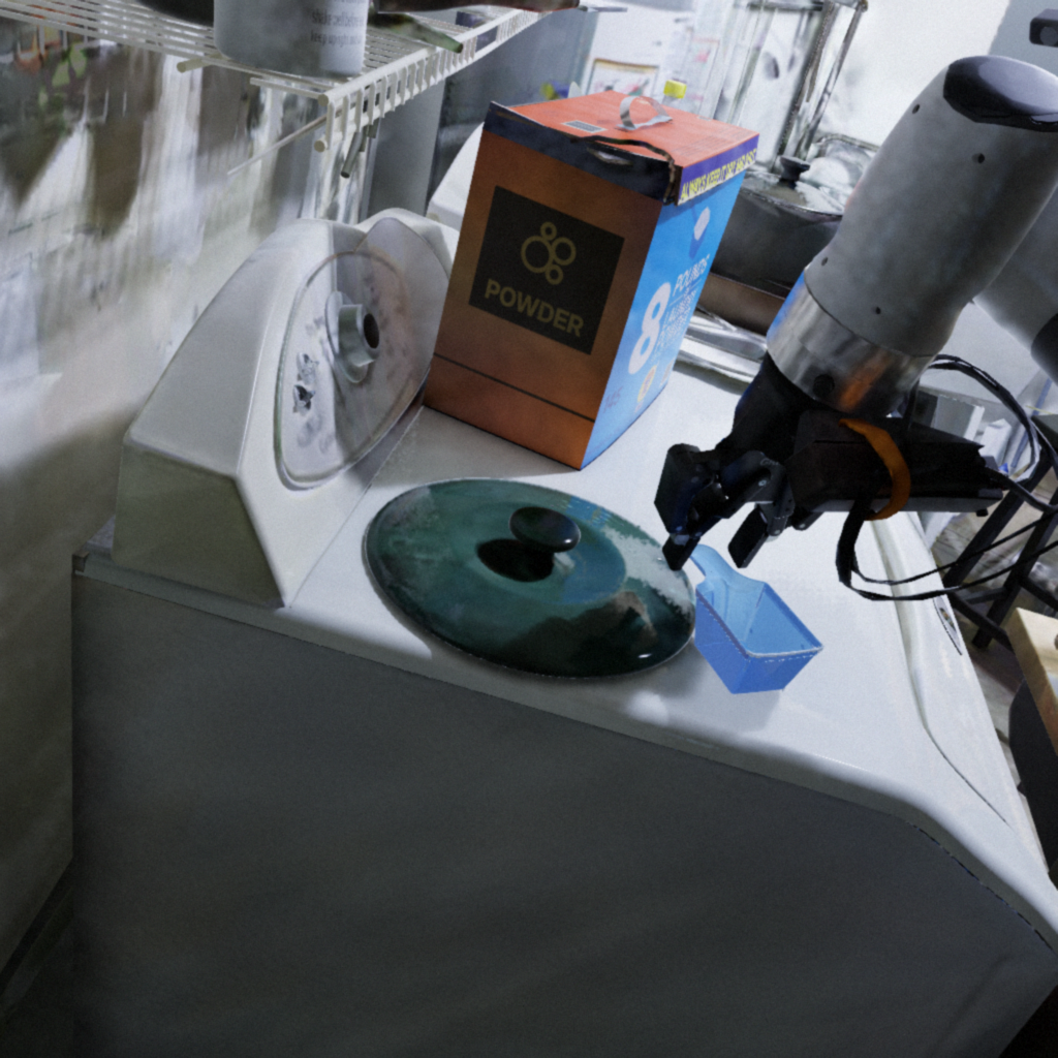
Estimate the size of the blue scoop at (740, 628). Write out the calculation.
Actual span ≈ 8.8 cm
Opposite edges: (699, 583), (789, 682)
Span in the image = √((789 − 699)² + (682 − 583)²) = 134 px
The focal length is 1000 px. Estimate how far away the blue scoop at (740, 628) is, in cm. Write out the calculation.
Distance = focal length × actual span ÷ span in the image = 1000 × 8.8 ÷ 134 = 65.7 cm
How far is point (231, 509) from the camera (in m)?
0.604
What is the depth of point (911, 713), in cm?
70.2
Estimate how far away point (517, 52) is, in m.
1.980
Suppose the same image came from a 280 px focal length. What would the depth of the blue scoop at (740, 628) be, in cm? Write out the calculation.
Distance = focal length × actual span ÷ span in the image = 280 × 8.8 ÷ 134 = 18.4 cm
